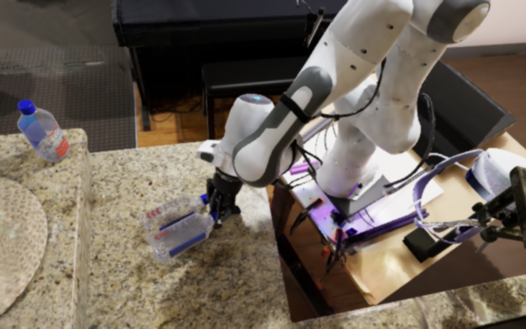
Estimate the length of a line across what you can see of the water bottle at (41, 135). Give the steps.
True size ~ 7.9 cm
Edges: (30, 144), (57, 124)
Apparent size = sqrt((57 - 30)**2 + (144 - 124)**2) = 34 px
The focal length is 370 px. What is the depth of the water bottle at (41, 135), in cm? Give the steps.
Depth = focal length * true size / apparent size = 370 * 7.9 / 34 = 86.0 cm
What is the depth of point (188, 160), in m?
1.093
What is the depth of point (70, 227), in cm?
83.0
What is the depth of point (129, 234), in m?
0.953
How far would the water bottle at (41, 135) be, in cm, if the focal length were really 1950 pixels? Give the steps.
Depth = focal length * true size / apparent size = 1950 * 7.9 / 34 = 453.1 cm
